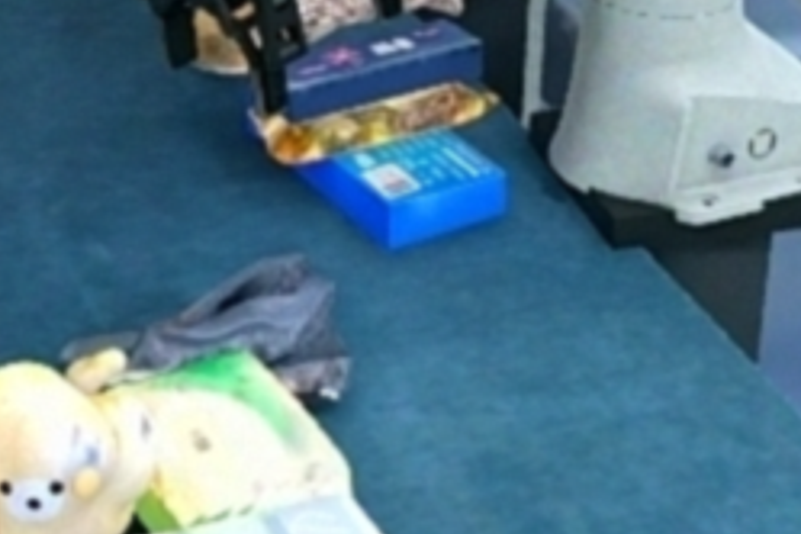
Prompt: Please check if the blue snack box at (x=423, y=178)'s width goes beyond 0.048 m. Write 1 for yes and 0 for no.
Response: 1

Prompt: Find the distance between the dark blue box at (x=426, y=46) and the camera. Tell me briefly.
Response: The depth of the dark blue box at (x=426, y=46) is 1.50 m.

